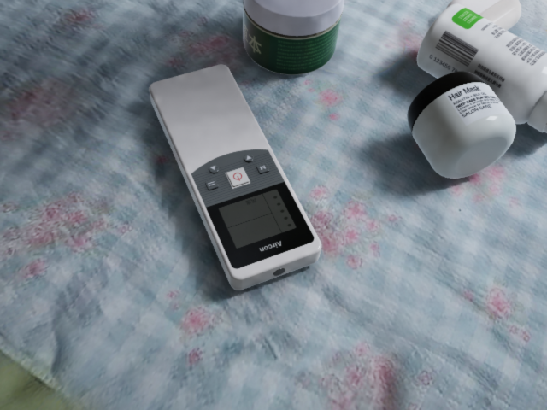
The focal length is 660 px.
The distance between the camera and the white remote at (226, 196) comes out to 38.0cm.
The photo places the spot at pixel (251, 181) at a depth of 38.6cm.
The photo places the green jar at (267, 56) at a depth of 44.8cm.
